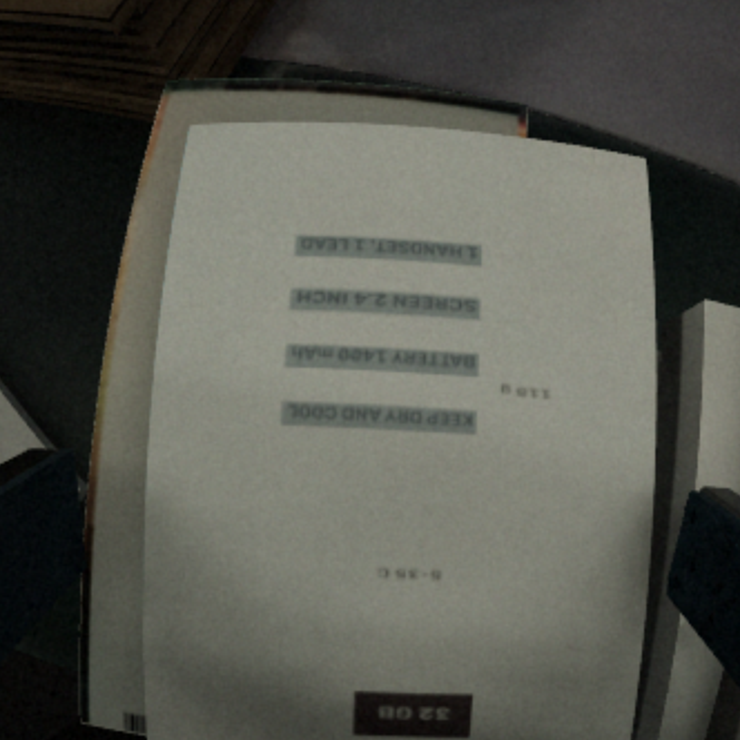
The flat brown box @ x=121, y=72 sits 28.7 cm from the camera.
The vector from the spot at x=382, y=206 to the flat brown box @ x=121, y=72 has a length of 24.9 cm.
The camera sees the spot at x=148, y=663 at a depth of 9.7 cm.
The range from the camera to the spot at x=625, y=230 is 11.2 cm.
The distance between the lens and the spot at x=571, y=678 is 9.6 cm.
